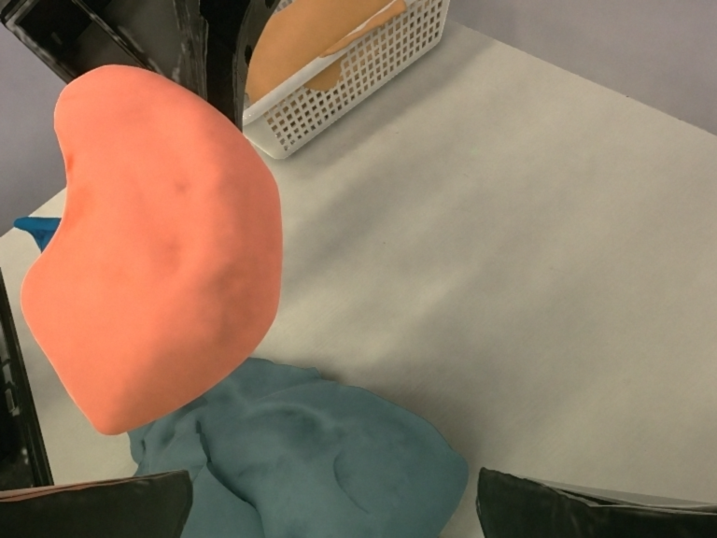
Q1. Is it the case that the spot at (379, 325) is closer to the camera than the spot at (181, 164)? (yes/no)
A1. No

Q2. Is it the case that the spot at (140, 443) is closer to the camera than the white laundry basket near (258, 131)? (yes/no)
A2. Yes

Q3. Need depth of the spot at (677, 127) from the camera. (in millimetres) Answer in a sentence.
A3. The camera's distance to the spot at (677, 127) comes out to 373 millimeters.

